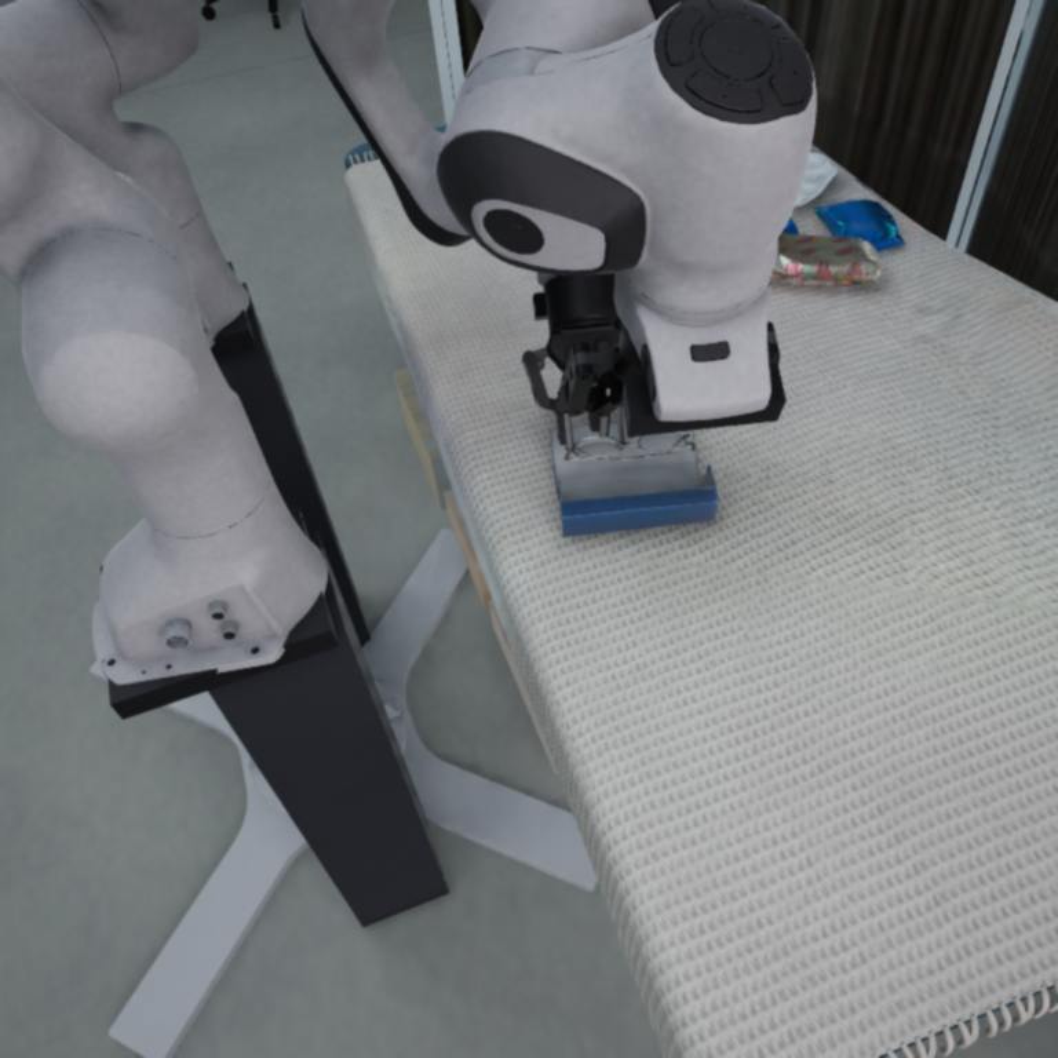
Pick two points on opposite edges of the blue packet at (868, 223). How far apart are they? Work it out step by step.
True size ≈ 11.9 cm
Edge pixels: (820, 206), (899, 234)
Size in pixels = √((899 - 820)² + (234 - 206)²) = 84 px
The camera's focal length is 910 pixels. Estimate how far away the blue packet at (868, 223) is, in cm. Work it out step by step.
Distance = focal length × true size / size in pixels = 910 × 11.9 / 84 = 128.9 cm
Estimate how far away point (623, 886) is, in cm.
70.8
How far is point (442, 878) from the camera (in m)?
1.373
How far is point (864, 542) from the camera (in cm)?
89.7
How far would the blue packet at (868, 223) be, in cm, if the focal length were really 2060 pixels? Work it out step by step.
Distance = focal length × true size / size in pixels = 2060 × 11.9 / 84 = 291.8 cm
